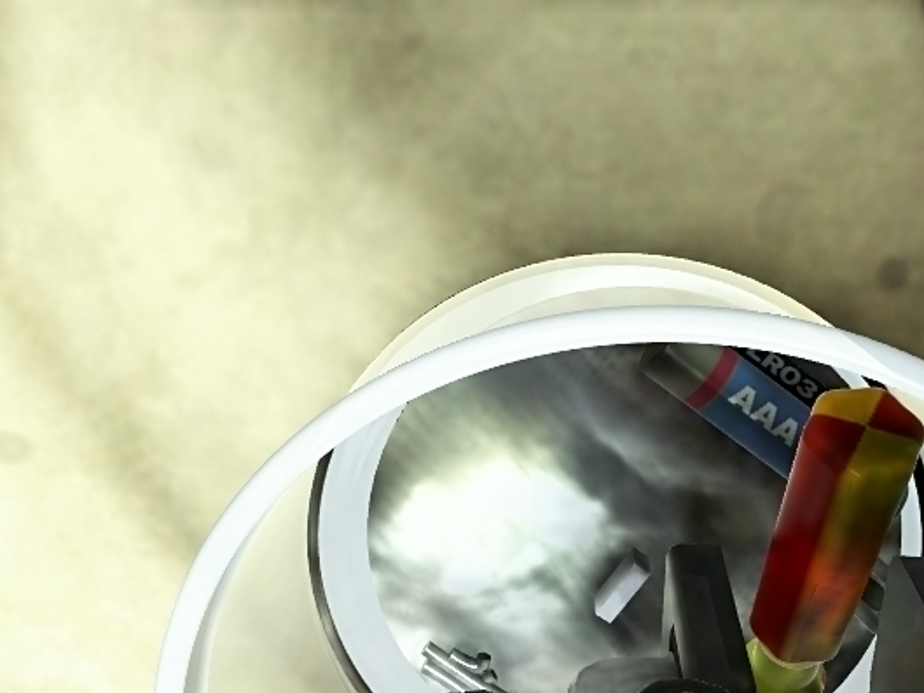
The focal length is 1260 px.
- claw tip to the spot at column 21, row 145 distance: 13 centimetres
